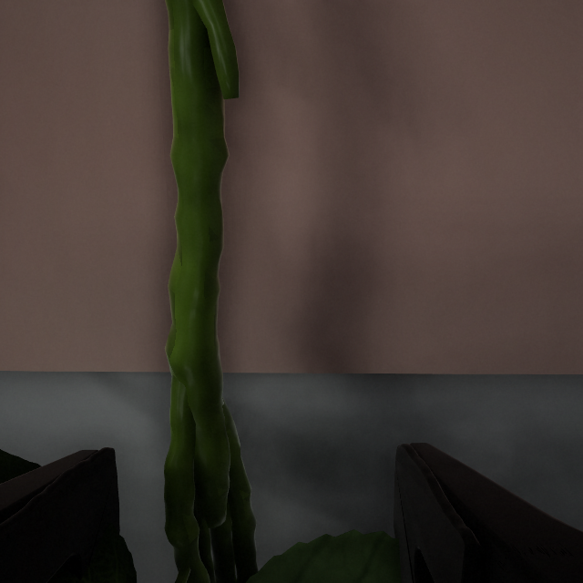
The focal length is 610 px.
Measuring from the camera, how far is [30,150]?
0.074 metres

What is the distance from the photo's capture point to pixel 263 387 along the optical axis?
96mm

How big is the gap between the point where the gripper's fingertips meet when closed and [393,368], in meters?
0.026

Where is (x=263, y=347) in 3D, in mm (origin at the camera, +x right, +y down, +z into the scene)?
(-4, 8, 87)

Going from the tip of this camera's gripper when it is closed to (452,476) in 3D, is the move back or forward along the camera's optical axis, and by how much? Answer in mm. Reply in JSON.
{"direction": "back", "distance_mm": 21}

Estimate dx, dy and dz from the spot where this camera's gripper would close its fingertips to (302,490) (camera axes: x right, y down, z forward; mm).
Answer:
(7, 8, 23)

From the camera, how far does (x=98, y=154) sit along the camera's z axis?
7.4 centimetres

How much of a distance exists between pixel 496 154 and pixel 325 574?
0.058 m

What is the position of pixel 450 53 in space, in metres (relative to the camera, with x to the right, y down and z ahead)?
(0.018, -0.027, 0.069)

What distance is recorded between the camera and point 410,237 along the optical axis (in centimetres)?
7.9

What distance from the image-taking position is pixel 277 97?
7.1 centimetres

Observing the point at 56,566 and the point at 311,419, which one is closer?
the point at 56,566

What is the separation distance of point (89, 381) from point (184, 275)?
0.131 feet

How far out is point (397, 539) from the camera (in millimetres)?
81

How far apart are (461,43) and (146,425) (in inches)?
2.89

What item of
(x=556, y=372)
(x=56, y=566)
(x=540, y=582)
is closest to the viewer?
(x=540, y=582)

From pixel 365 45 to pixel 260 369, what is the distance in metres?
0.046

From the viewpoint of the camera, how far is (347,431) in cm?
10.1

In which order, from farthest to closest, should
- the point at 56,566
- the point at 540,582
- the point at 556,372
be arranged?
the point at 556,372 → the point at 56,566 → the point at 540,582

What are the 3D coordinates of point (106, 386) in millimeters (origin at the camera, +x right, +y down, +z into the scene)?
(-29, 15, 96)

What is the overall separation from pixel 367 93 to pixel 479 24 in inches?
0.55

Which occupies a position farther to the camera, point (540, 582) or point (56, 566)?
point (56, 566)

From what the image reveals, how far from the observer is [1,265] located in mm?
81

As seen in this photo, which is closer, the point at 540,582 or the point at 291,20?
the point at 540,582

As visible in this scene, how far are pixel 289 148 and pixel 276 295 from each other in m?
0.020

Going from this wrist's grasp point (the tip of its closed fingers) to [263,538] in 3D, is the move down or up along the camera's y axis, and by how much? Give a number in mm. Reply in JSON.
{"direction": "down", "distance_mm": 19}

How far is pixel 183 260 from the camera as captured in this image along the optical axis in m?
0.065
